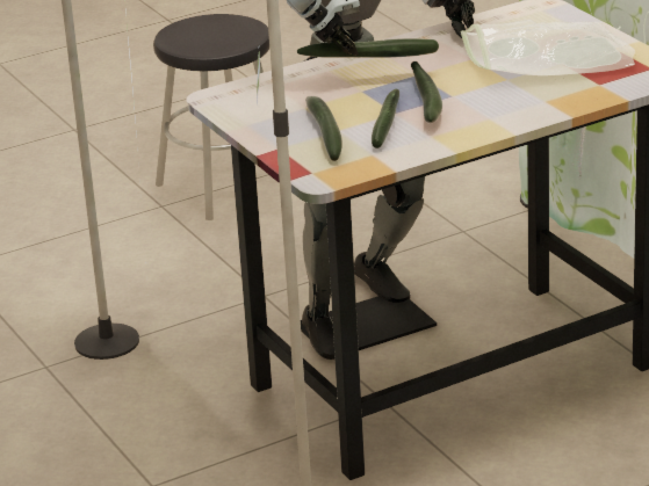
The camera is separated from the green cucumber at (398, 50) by 15.3 ft.
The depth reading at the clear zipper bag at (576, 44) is 15.4 ft.
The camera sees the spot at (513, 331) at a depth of 17.0 ft.
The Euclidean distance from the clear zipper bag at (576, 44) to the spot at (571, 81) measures 0.3 ft.
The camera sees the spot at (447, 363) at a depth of 16.6 ft.
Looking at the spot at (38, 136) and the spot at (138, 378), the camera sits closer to the spot at (138, 378).
